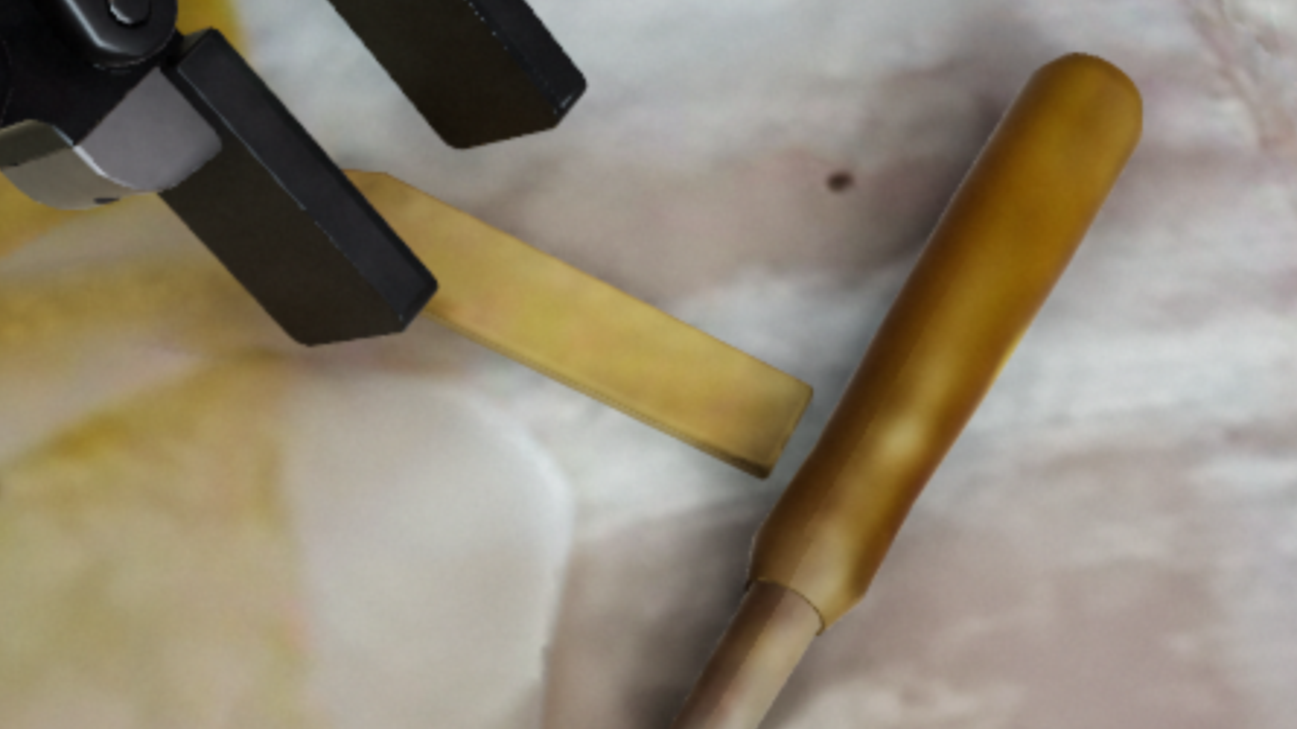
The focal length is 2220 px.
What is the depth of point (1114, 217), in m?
0.291
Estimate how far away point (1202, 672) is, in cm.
25.3
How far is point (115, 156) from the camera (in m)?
0.218
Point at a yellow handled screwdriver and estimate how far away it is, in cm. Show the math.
Position in the image: (843, 529)
Opposite edges: (813, 448), (911, 505)
Size in pixels = √((911 - 813)² + (505 - 448)²) = 113 px
True size ≈ 1.3 cm
Depth = focal length · true size / size in pixels = 2220 · 1.3 / 113 = 25.5 cm
